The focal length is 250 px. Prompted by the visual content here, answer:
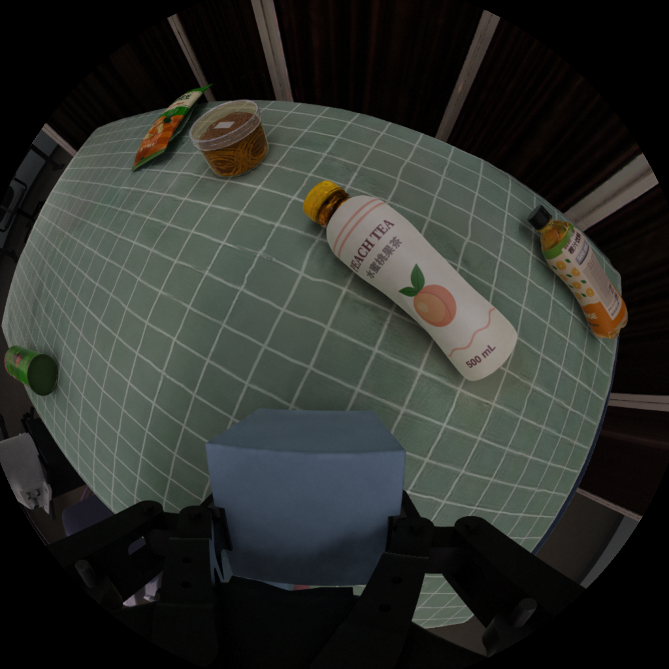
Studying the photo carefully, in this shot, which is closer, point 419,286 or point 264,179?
point 419,286

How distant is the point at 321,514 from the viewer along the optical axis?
0.070 metres

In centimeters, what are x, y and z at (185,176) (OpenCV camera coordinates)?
(-20.2, -21.5, 24.5)

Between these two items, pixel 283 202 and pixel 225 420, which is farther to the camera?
pixel 283 202

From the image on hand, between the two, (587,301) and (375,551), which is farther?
(587,301)

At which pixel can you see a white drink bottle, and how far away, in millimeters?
(366,252), 175 millimeters

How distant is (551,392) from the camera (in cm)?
21.3

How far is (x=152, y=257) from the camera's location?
231mm

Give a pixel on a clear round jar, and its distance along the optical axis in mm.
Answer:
(244,161), 222 mm

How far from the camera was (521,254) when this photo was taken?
0.230 meters

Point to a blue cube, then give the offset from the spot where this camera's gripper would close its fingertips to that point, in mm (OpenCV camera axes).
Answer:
(281, 498), offset (-7, -23, -31)

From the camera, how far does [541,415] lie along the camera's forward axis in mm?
210

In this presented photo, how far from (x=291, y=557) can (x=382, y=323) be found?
194 mm

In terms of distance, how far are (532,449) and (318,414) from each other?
27.5 cm

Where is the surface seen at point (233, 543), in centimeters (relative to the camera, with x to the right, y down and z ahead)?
(-4.0, 8.4, 6.8)

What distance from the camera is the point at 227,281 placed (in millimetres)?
230

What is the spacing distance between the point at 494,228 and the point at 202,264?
33.8cm

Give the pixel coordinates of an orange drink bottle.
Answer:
[594,301]

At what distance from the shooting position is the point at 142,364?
0.221m

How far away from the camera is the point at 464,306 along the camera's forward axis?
0.165m
